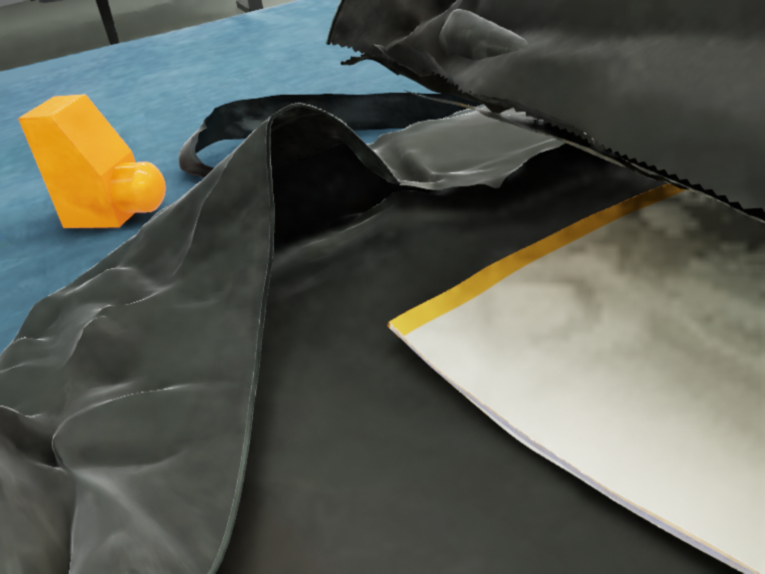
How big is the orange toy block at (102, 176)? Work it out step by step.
Real span ≈ 7.2 cm
Edges: (69, 95), (122, 224)
Span in the image = √((122 − 69)² + (224 − 95)²) = 139 px
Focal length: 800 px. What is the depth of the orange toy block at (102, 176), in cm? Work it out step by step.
Distance = focal length × real span / span in the image = 800 × 7.2 / 139 = 41.4 cm
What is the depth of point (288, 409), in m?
0.26
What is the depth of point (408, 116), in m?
0.47
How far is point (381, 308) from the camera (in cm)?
29.5
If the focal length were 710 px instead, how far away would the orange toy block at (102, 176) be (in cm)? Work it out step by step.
Distance = focal length × real span / span in the image = 710 × 7.2 / 139 = 36.8 cm
